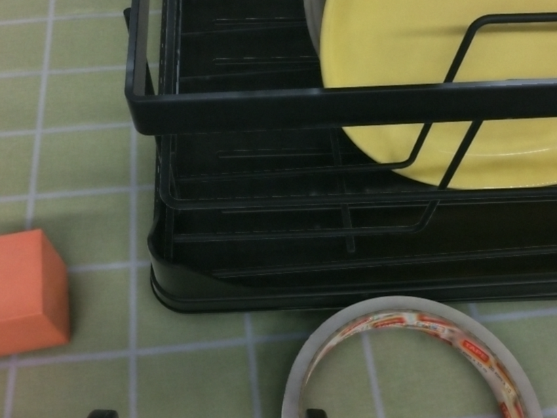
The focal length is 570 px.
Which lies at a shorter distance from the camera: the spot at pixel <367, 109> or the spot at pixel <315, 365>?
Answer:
It looks like the spot at pixel <367, 109> is nearer.
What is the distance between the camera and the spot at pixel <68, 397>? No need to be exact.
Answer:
I'd estimate 22 cm.
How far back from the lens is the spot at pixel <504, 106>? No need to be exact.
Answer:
Depth: 14 cm.
